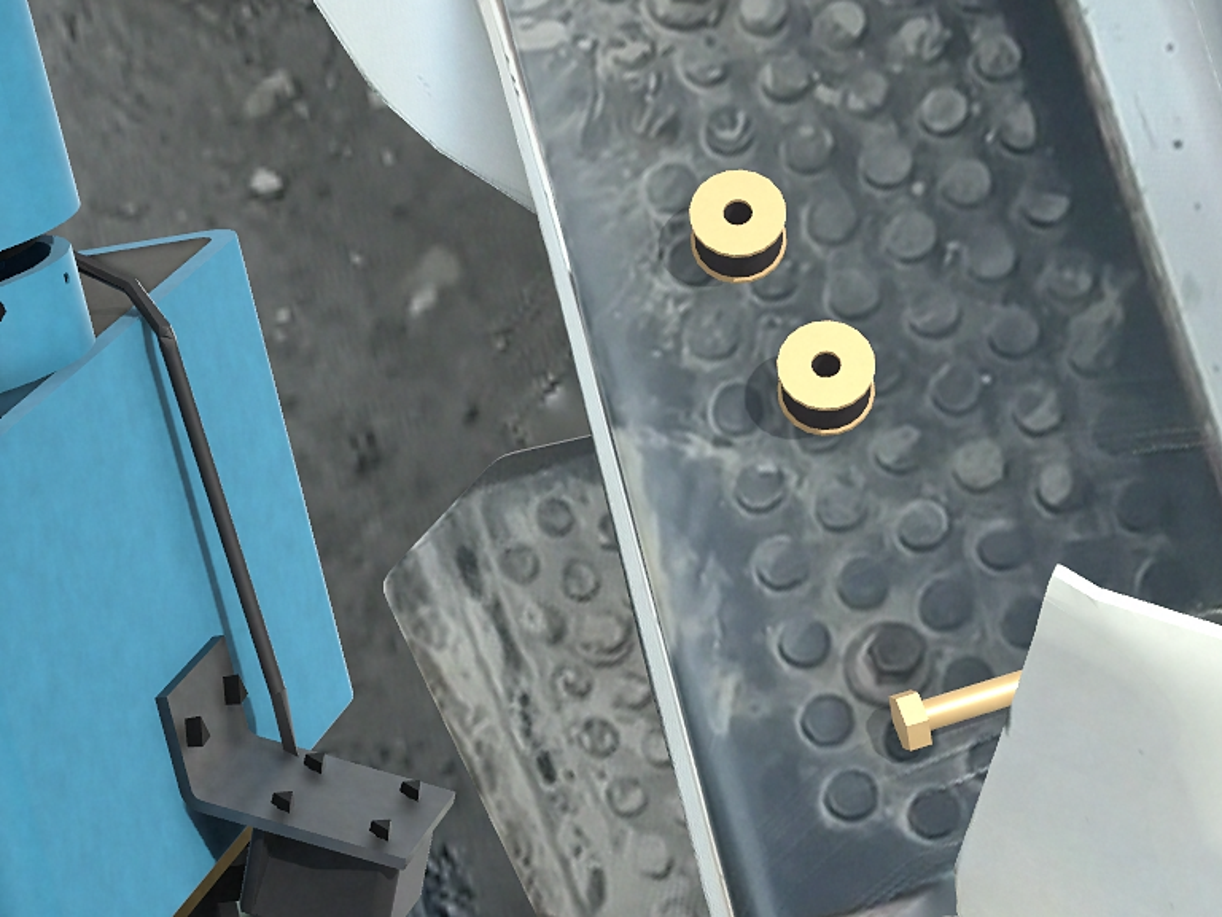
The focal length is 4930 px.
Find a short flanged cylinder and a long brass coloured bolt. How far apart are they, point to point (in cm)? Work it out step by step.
Short flanged cylinder: pixel (723, 241), depth ~ 131.7 cm
Long brass coloured bolt: pixel (958, 704), depth ~ 126.5 cm
Gap in the image plane ~ 13.6 cm
Depth gap = 131.7 - 126.5 = 5.2 cm
Straight-line distance = sqrt(gap in the image plane**2 + depth gap**2) = sqrt(13.6**2 + 5.2**2) = 14.6 cm
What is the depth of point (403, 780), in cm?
77.6
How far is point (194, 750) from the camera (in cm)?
75.8
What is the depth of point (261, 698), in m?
0.79
